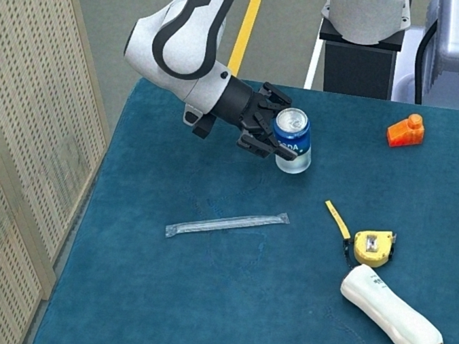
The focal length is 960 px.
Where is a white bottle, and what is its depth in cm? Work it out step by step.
Position in the image: (386, 308)
Opposite edges: (381, 329), (405, 302)
Size in pixels = √((405 − 381)² + (329 − 302)²) = 36 px
True size ≈ 5.8 cm
Distance from the camera = focal length × true size ÷ size in pixels = 960 × 5.8 ÷ 36 = 154.7 cm
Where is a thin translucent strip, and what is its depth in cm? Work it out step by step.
Position in the image: (210, 223)
Opposite edges: (165, 231), (287, 217)
Size in pixels = √((287 − 165)² + (231 − 217)²) = 123 px
True size ≈ 21.9 cm
Distance from the camera = focal length × true size ÷ size in pixels = 960 × 21.9 ÷ 123 = 170.9 cm
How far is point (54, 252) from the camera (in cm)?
249.9
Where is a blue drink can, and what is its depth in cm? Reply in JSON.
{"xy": [290, 125], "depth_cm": 163.5}
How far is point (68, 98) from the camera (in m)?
2.41
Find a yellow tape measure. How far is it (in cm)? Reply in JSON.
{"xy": [368, 252], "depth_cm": 164.1}
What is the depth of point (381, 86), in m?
2.04
